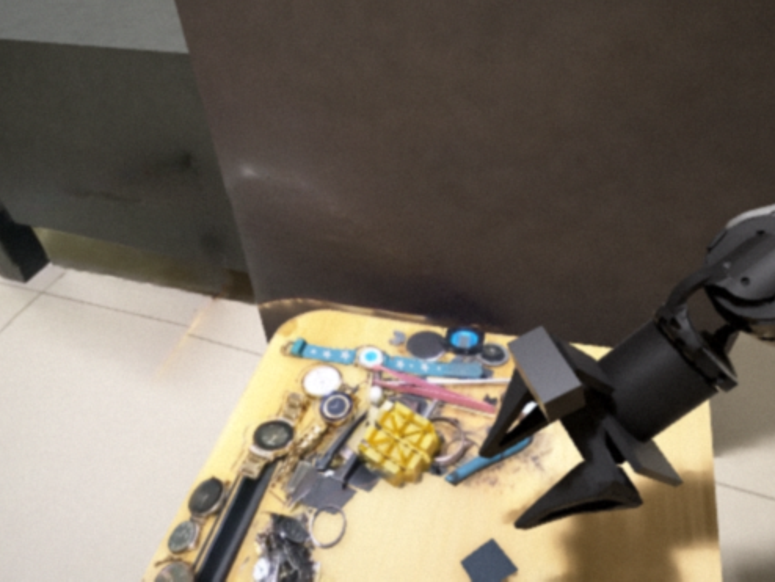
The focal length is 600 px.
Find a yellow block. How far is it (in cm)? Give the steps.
Position in the image: (399, 444)
Endpoints: (368, 426), (429, 465)
Apparent size = √((429 − 368)² + (465 − 426)²) = 72 px
Physical size ≈ 6.5 cm
Distance from the camera = focal length × physical size ÷ apparent size = 600 × 6.5 ÷ 72 = 54.2 cm
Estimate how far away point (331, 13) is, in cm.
53.5
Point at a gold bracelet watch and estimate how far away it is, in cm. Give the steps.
Position in the image: (269, 446)
Endpoints: (254, 479), (298, 392)
Apparent size = √((298 − 254)² + (479 − 392)²) = 97 px
Physical size ≈ 9.6 cm
Distance from the camera = focal length × physical size ÷ apparent size = 600 × 9.6 ÷ 97 = 59.4 cm
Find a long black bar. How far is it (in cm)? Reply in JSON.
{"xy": [220, 546], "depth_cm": 49.3}
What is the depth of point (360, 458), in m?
0.543
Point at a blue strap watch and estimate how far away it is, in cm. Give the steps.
Position in the image: (432, 371)
Endpoints: (357, 358), (483, 371)
Apparent size = √((483 − 357)² + (371 − 358)²) = 127 px
Physical size ≈ 13.0 cm
Distance from the camera = focal length × physical size ÷ apparent size = 600 × 13.0 ÷ 127 = 61.4 cm
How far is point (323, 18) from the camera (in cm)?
54.0
